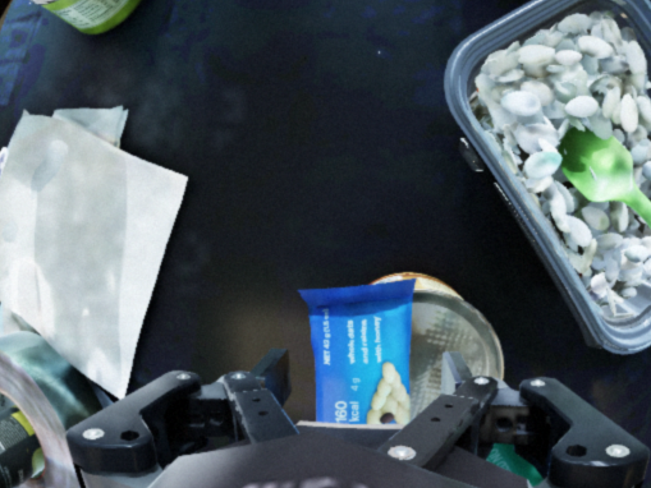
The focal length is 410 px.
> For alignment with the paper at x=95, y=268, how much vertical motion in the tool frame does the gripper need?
up 3.2 cm
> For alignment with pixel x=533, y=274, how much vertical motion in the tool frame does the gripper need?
up 3.3 cm
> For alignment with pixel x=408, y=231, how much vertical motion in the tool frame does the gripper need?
up 6.0 cm
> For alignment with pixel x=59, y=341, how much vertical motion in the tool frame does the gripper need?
down 2.6 cm
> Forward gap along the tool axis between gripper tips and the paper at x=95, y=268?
5.1 cm
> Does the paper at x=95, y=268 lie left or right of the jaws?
left
